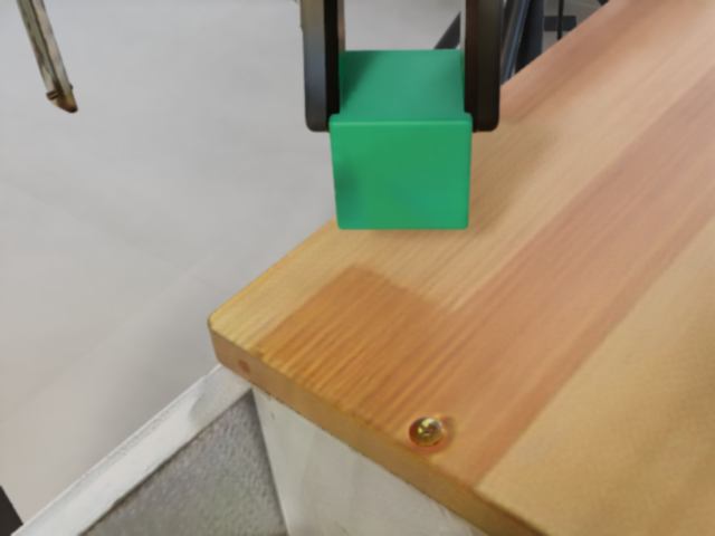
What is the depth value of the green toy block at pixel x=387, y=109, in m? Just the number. 0.197
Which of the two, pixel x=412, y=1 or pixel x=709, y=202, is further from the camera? pixel x=412, y=1
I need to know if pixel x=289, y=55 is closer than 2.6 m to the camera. yes
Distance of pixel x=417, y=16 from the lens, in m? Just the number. 1.534
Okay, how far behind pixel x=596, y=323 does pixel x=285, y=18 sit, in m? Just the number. 1.357
